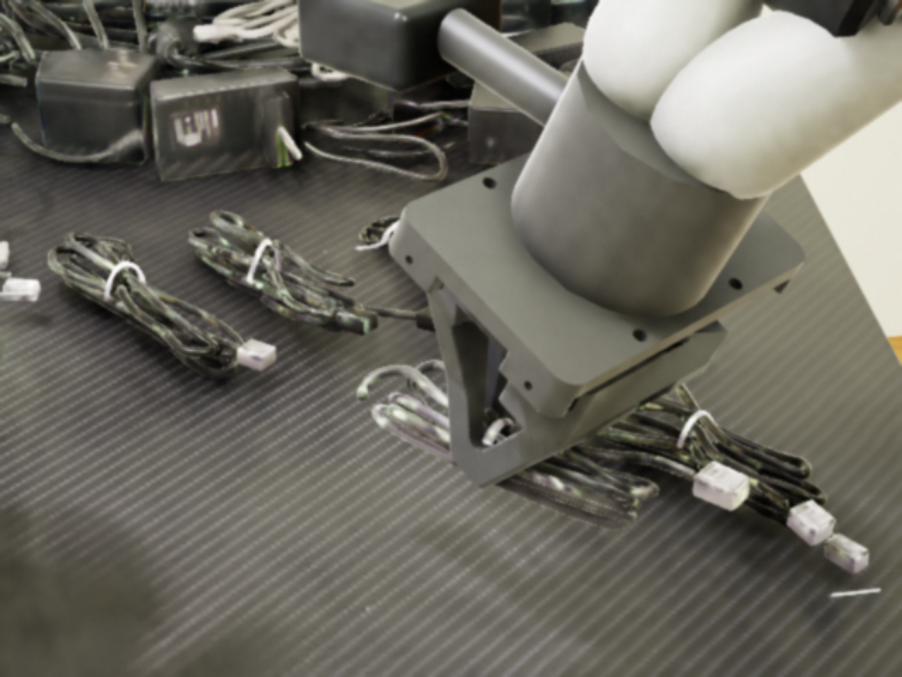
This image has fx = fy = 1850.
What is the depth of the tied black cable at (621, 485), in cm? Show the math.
True size ≈ 2.2 cm
Opposite edges: (616, 530), (625, 451)
Size in the image = √((625 − 616)² + (530 − 451)²) = 80 px
Distance = focal length × true size / size in the image = 1850 × 2.2 / 80 = 50.9 cm
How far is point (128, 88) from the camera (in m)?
0.833
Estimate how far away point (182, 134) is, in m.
0.833
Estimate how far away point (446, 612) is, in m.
0.573
